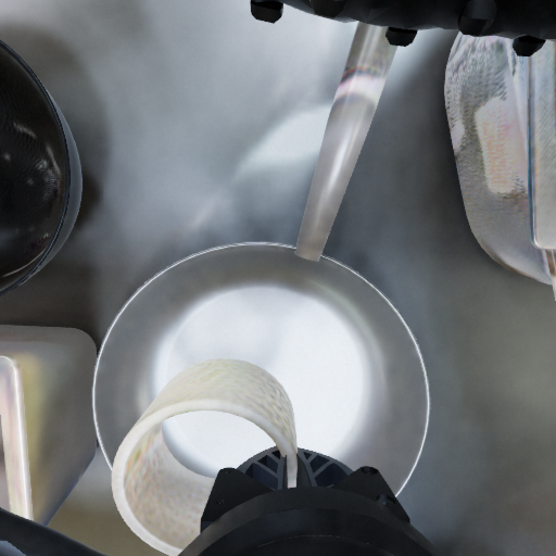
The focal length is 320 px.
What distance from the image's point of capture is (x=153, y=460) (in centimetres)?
18.5

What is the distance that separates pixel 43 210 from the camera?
25.8 centimetres

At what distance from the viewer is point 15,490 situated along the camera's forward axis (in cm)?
18.2

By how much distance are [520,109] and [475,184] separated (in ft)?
0.26

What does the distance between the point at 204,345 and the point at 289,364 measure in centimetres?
7.4

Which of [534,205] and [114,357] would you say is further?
[114,357]

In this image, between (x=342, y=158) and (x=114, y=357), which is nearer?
(x=342, y=158)

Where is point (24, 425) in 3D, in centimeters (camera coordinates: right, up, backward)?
(-14.2, -8.2, -17.8)

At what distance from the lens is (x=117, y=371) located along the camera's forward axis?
0.25m

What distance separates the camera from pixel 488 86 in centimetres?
18.8

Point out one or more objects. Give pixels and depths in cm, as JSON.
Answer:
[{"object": "tape roll", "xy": [237, 387], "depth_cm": 16.0}]

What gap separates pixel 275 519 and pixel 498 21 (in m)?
0.08

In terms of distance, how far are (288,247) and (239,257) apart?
43 mm

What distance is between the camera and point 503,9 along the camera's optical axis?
0.050ft

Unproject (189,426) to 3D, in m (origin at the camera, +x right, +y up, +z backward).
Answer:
(-0.079, -0.132, -0.283)

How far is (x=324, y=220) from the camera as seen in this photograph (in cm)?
20.5

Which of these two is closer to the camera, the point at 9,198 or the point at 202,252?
the point at 202,252

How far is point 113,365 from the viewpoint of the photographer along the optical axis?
24.6 centimetres
